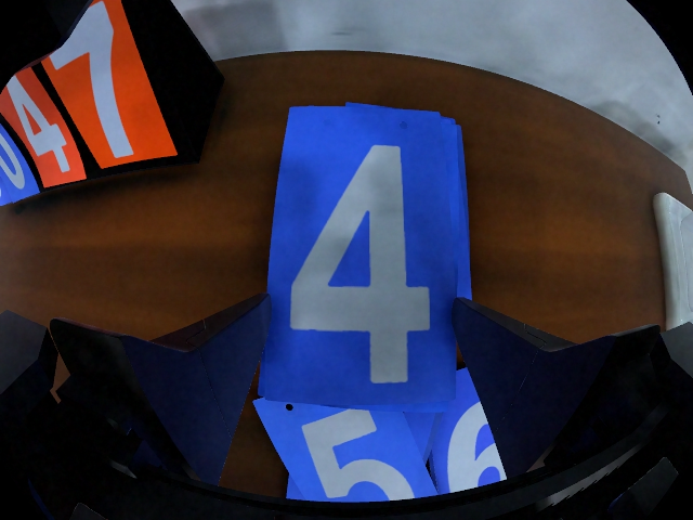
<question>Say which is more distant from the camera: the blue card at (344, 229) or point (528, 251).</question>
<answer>Point (528, 251) is more distant.</answer>
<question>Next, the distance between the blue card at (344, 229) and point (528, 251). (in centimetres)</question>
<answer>Roughly 14 centimetres.</answer>
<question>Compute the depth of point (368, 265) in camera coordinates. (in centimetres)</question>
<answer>Approximately 11 centimetres.</answer>
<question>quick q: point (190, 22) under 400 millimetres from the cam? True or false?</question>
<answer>True</answer>
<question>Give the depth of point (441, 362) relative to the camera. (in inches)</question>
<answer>The depth is 4 inches.</answer>
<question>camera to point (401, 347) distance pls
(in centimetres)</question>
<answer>11 centimetres from the camera.</answer>
